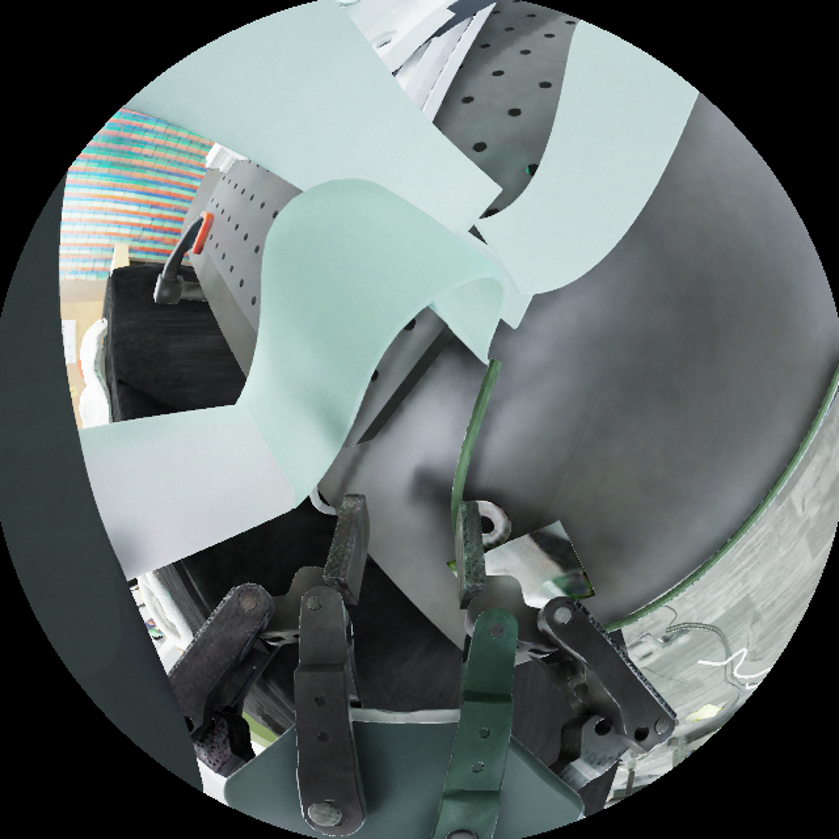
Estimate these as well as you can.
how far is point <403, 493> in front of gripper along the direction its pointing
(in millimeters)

19 millimeters

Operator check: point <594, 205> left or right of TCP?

right

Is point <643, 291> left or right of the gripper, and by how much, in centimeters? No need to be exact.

right 8 centimeters

